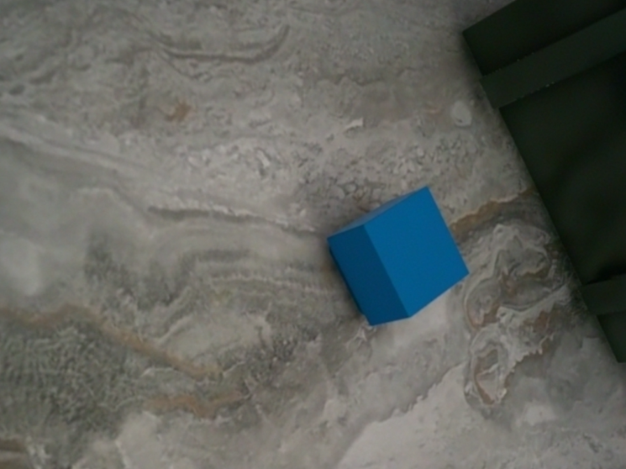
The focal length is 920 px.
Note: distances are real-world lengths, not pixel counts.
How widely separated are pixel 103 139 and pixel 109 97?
0.49 inches

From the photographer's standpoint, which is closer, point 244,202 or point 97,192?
point 97,192

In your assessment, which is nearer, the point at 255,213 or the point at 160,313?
the point at 160,313

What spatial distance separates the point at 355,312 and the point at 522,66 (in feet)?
0.362

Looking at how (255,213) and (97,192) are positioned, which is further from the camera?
(255,213)

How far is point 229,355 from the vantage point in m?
0.263

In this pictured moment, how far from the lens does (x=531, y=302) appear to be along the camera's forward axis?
0.344 metres

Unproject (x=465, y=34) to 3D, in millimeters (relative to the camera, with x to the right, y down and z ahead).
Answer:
(58, -76, 350)

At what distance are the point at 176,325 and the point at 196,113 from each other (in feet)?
0.210

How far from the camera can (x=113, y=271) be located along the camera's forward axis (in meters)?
0.248

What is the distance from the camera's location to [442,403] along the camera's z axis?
1.005 feet

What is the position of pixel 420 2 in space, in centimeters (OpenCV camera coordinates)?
(4.0, -8.7, 34.4)

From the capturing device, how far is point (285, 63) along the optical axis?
299 millimetres

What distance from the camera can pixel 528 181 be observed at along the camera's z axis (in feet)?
1.175

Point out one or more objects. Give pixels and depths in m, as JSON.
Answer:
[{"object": "blue toy brick", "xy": [392, 243], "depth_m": 0.276}]

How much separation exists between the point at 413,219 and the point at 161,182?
0.254 ft

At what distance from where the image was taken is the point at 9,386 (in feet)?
0.739

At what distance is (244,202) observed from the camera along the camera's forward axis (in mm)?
278
